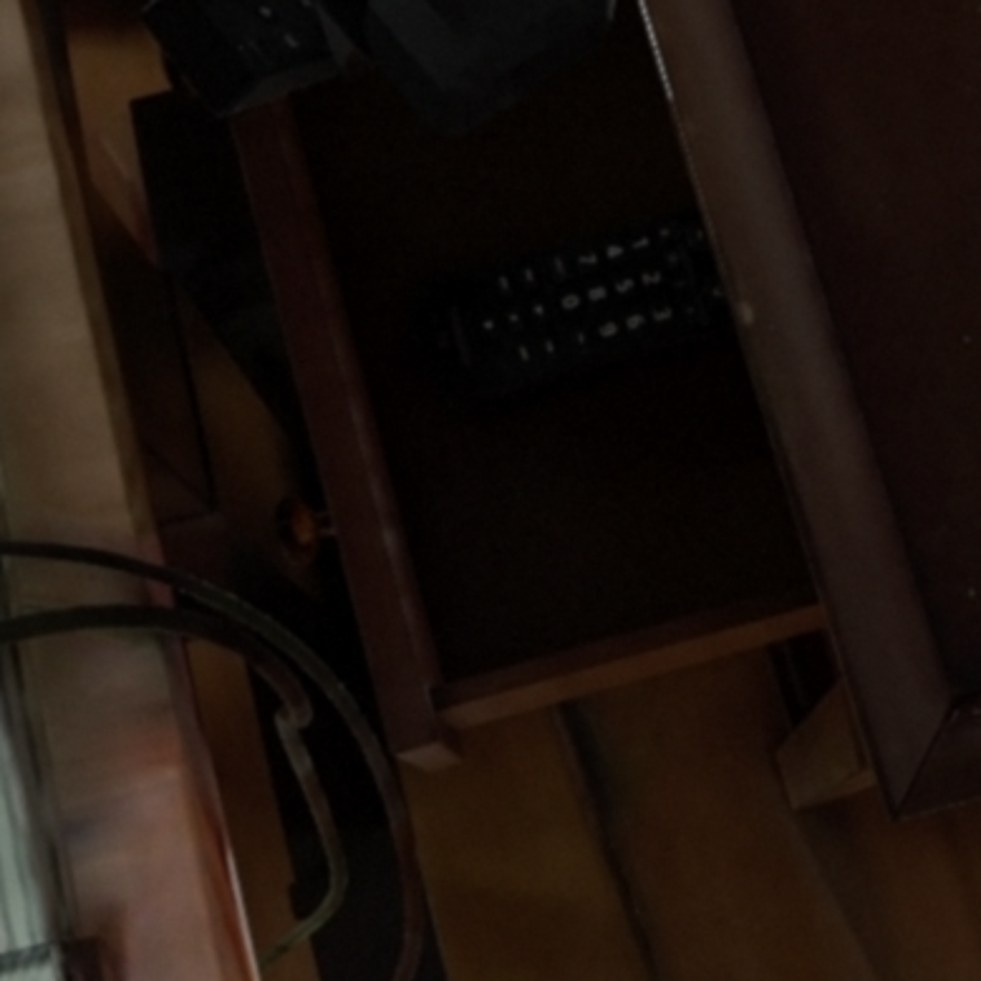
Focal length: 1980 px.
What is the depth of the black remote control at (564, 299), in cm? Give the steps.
True size: about 5.0 cm
Edges: (550, 247), (585, 370)
Size in the image = sqrt((585 - 550)^2 + (370 - 247)^2) = 128 px
Distance from the camera = focal length * true size / size in the image = 1980 * 5.0 / 128 = 77.3 cm
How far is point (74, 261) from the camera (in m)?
0.606
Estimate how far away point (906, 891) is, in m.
1.224
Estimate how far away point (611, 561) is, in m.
0.749
